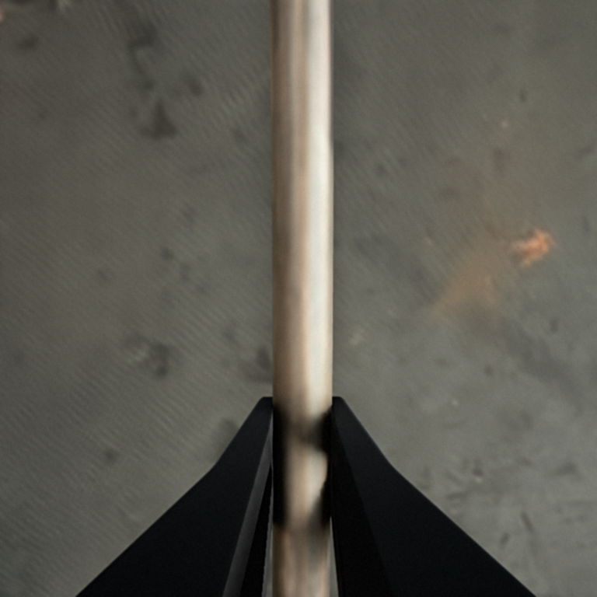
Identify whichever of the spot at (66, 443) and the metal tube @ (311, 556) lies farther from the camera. The spot at (66, 443)
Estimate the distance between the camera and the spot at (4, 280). 0.164 metres
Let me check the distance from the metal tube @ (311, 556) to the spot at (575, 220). 0.140 metres
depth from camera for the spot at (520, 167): 0.160 metres
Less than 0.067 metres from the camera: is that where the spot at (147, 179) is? No
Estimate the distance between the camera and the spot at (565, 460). 0.166 metres
